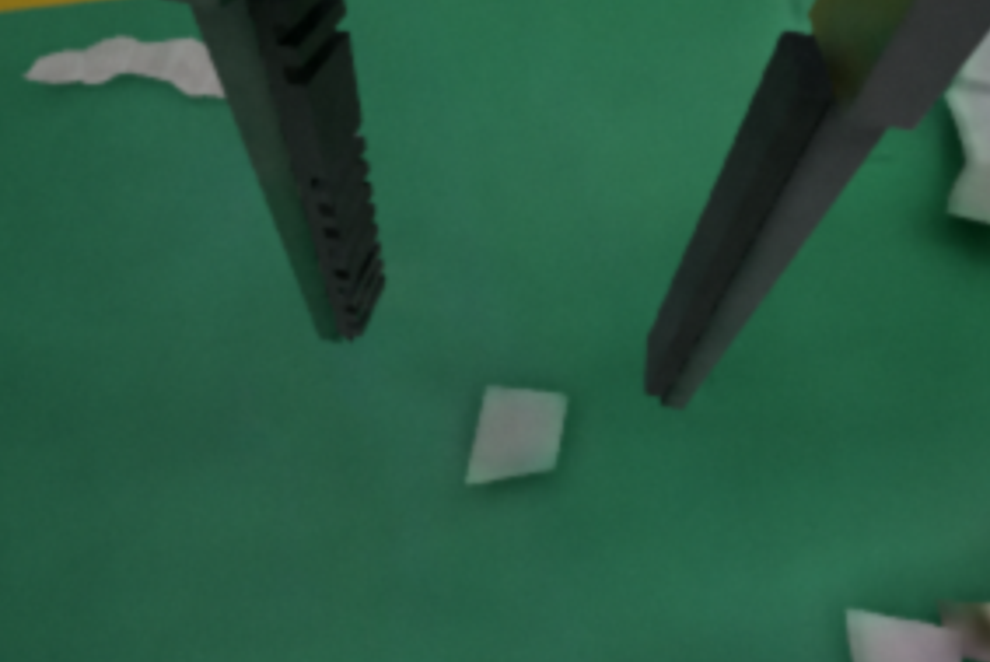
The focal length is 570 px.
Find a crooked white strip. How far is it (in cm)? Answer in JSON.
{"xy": [173, 64], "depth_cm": 20.9}
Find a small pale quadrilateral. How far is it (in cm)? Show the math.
Position in the image: (512, 432)
Opposite edges: (510, 475), (525, 389)
Size in the image = √((525 − 510)² + (475 − 389)²) = 87 px
True size ≈ 2.3 cm
Distance from the camera = focal length × true size ÷ size in the image = 570 × 2.3 ÷ 87 = 15.1 cm
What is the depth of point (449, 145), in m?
0.20
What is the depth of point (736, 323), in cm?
7.4
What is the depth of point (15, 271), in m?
0.17
